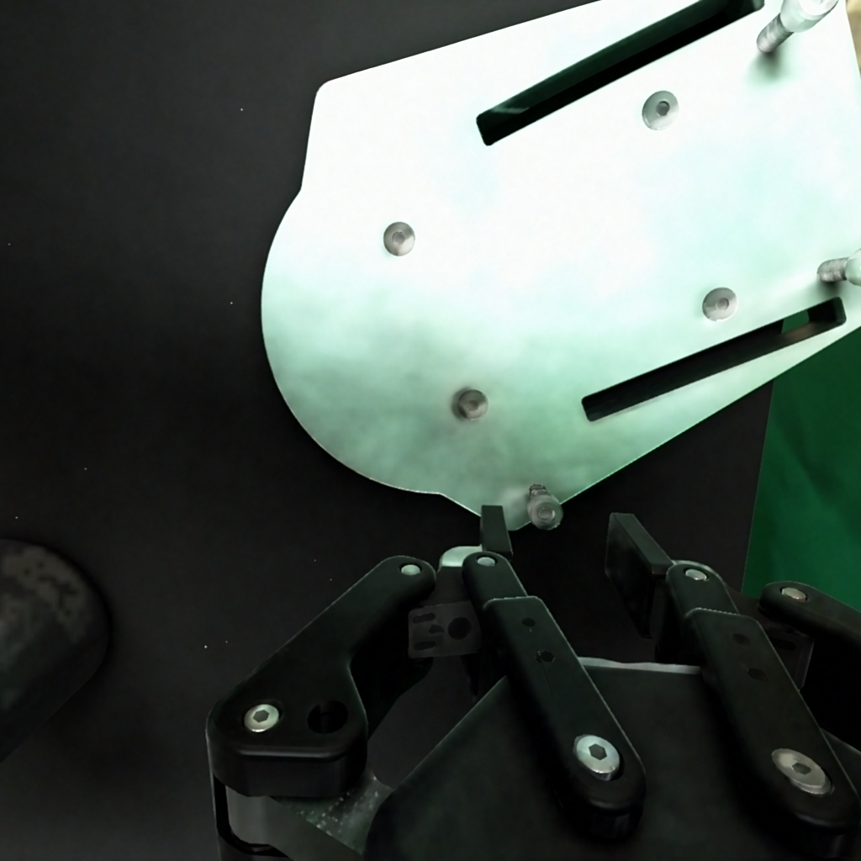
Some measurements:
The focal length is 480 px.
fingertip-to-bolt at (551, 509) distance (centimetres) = 2.1
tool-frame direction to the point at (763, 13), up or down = up
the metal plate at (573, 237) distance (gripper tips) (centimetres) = 10.9
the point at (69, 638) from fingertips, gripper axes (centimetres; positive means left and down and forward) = 21.9, 8.0, 3.6
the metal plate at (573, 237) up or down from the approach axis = up
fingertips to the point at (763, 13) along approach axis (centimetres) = 4.0
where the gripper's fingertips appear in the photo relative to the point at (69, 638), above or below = above
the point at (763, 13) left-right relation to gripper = right
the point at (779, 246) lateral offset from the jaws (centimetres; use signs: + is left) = -8.2
